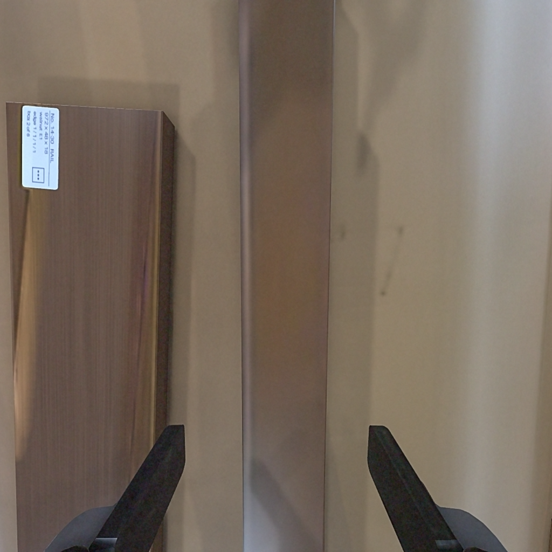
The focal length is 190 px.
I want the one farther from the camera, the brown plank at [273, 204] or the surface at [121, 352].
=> The surface at [121, 352] sits farther back.
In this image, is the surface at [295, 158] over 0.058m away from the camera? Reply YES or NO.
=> YES
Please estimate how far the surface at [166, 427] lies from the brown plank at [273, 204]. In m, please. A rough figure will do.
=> I get 0.12m.
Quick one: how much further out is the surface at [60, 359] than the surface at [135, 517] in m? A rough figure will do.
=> 0.10m farther.
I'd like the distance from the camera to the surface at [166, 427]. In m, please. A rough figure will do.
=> It's about 0.08m away.
